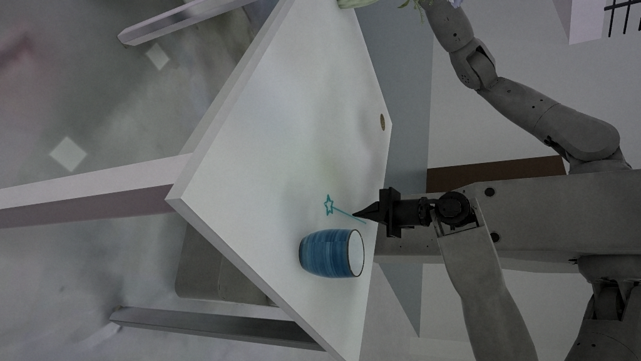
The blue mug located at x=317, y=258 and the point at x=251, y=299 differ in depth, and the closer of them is the blue mug located at x=317, y=258.
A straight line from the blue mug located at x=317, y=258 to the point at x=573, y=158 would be eighty-three centimetres long.
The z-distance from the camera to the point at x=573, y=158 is one hundred centimetres.
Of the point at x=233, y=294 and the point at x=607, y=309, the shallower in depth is the point at x=607, y=309.
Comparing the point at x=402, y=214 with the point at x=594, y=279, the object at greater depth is the point at x=594, y=279.
